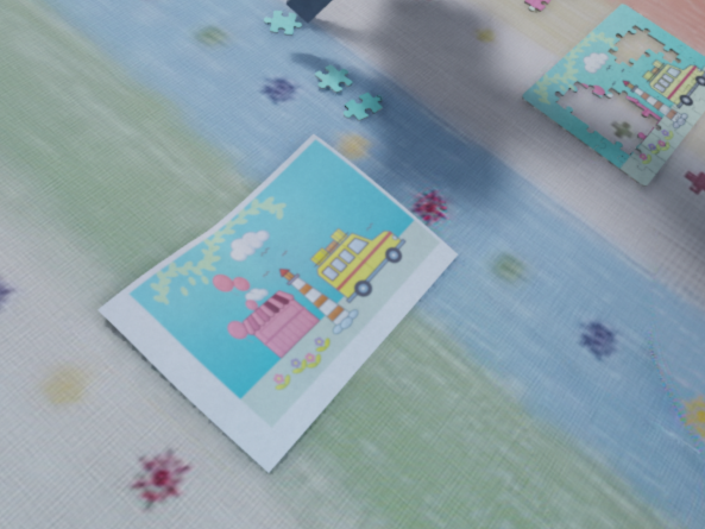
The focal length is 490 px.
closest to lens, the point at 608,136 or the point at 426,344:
point at 426,344
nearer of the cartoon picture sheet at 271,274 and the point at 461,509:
point at 461,509
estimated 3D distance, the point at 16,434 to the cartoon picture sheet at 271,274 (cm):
13.0
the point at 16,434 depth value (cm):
20.8
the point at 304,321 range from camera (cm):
24.5
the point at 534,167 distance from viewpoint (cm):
31.2
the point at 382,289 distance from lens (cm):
25.7
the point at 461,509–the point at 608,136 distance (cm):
26.0
